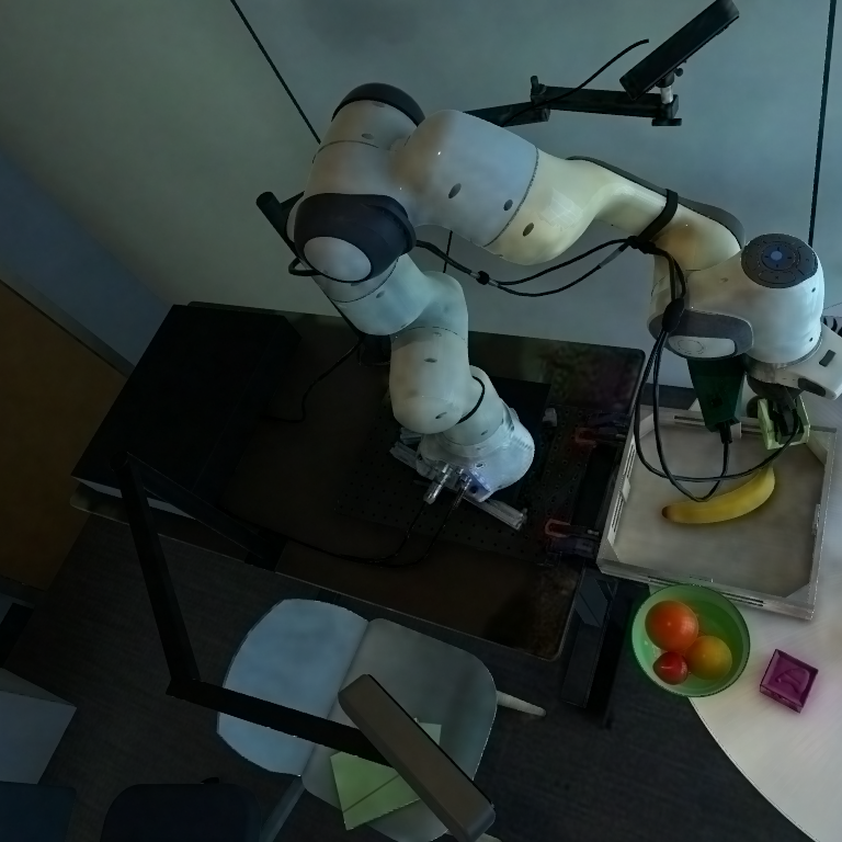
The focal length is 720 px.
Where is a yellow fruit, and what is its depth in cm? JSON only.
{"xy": [709, 657], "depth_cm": 98.0}
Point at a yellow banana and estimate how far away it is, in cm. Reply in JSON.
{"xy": [765, 480], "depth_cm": 109.5}
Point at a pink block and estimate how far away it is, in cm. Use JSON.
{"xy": [788, 686], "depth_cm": 94.4}
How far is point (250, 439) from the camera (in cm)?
159.6
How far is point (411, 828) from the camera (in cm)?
165.8
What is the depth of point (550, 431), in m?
1.338
